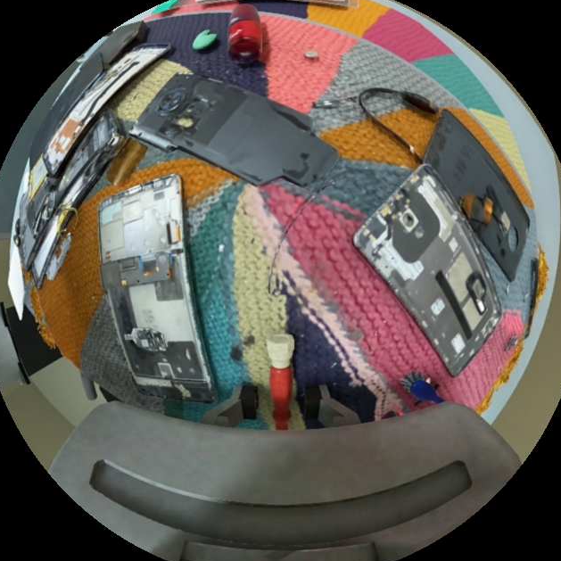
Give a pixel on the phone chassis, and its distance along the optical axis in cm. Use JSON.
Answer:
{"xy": [188, 376], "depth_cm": 12.2}

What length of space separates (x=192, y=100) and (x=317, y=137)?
0.297ft

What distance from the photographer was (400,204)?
0.102m

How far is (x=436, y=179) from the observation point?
0.097m

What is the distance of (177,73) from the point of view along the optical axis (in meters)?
0.089

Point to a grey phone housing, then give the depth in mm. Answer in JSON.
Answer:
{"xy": [428, 286], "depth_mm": 109}

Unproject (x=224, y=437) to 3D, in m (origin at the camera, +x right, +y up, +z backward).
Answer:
(-0.024, -0.065, -0.068)

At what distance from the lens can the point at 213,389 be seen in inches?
4.79

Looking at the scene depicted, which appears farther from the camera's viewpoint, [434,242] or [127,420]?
[434,242]

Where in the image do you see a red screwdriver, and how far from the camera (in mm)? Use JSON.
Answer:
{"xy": [284, 348], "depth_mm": 106}

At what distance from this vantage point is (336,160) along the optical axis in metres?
0.102

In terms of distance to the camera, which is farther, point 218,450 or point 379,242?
point 379,242

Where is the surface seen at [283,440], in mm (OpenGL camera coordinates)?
(1, -65, -68)

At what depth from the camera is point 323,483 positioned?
1.80 inches

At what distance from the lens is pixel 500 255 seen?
4.19 inches

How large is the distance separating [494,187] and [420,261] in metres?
0.121

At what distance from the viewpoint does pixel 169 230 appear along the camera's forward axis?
0.354 feet

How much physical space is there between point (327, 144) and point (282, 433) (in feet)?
0.488

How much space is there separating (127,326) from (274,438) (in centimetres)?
12.1

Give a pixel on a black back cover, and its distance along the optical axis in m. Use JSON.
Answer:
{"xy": [480, 207], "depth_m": 0.092}

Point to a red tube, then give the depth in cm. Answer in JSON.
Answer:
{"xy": [245, 51], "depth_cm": 7.7}
